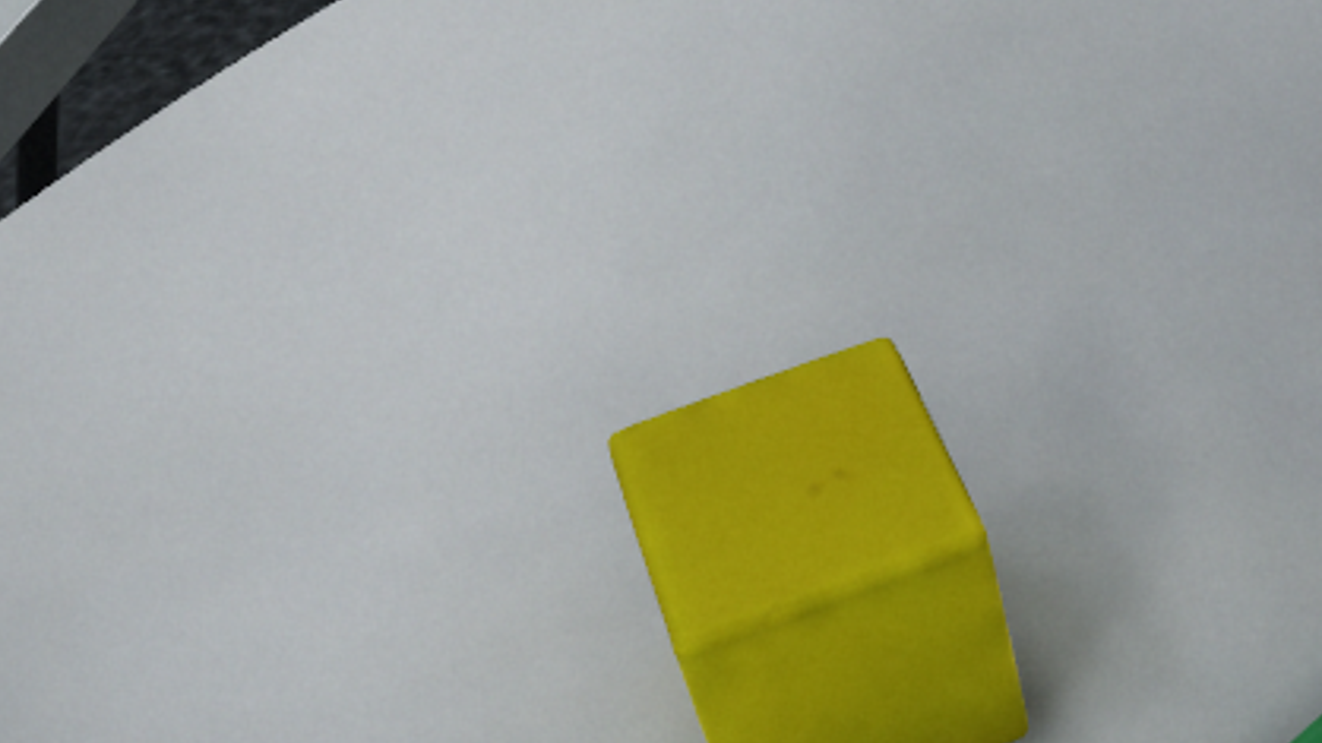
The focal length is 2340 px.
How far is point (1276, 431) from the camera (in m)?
0.42
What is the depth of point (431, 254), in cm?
50.2
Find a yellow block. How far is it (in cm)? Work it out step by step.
Location: (833, 630)
Endpoints: (671, 639), (983, 527)
Size in pixels = √((983 - 671)² + (639 - 527)²) = 331 px
Actual size ≈ 4.9 cm
Depth = focal length · actual size / size in pixels = 2340 · 4.9 / 331 = 34.6 cm
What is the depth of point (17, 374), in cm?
49.7
